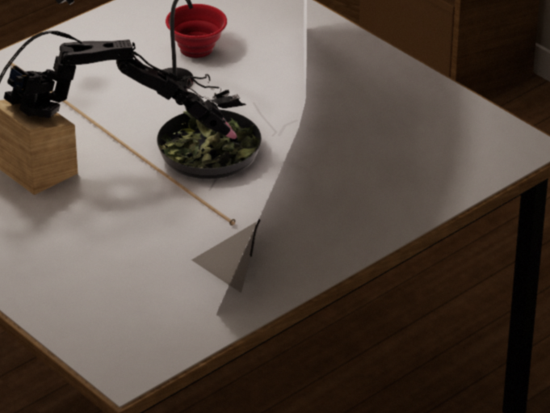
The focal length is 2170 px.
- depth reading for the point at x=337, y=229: 4.29 m
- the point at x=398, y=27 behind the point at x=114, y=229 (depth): 1.71 m
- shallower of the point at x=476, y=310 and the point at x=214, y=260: the point at x=214, y=260
